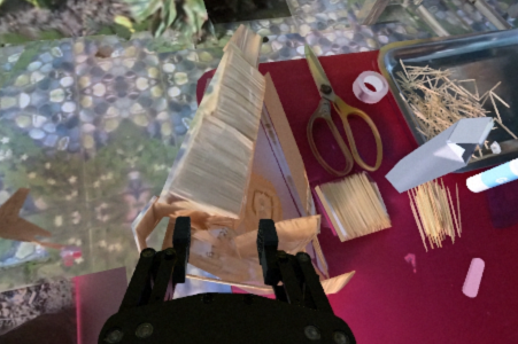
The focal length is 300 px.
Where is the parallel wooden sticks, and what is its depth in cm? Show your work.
Position in the image: (360, 218)
Endpoints: (342, 177), (364, 234)
Size in the image = sqrt((364 - 342)**2 + (234 - 177)**2) = 61 px
Real size ~ 7.1 cm
Depth = focal length * real size / size in the image = 300 * 7.1 / 61 = 34.9 cm
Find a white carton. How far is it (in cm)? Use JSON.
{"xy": [410, 176], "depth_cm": 35.1}
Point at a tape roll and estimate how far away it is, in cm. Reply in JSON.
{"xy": [384, 85], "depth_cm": 41.4}
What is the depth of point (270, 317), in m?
0.112
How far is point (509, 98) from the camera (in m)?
0.448
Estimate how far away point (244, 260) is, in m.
0.326
